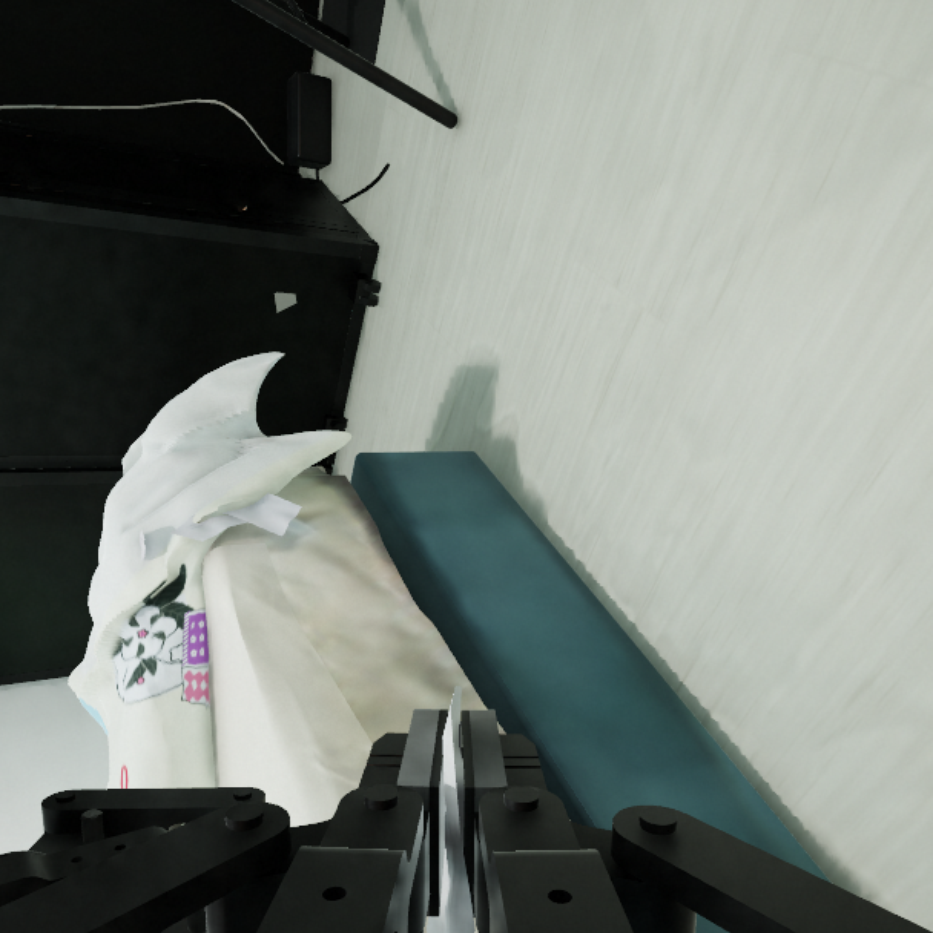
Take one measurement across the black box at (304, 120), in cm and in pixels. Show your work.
Physical size ≈ 9.2 cm
Opposite edges: (286, 120), (331, 120)
Size in pixels = 331 - 286 = 45 px
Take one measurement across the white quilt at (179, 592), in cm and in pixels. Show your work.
Physical size ≈ 52.0 cm
Opposite edges: (109, 774), (274, 351)
Size in pixels = √((274 - 109)² + (774 - 351)²) = 454 px
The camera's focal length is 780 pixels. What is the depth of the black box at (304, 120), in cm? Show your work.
Distance from the camera = focal length · physical size / size in pixels = 780 · 9.2 / 45 = 159.5 cm
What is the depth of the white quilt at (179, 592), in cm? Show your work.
Distance from the camera = focal length · physical size / size in pixels = 780 · 52.0 / 454 = 89.3 cm
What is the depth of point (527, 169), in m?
1.04
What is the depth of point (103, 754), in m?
1.70
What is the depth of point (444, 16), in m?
1.18
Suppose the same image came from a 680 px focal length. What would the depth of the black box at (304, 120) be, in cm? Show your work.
Distance from the camera = focal length · physical size / size in pixels = 680 · 9.2 / 45 = 139.0 cm
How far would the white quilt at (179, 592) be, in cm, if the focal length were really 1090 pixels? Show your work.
Distance from the camera = focal length · physical size / size in pixels = 1090 · 52.0 / 454 = 124.8 cm
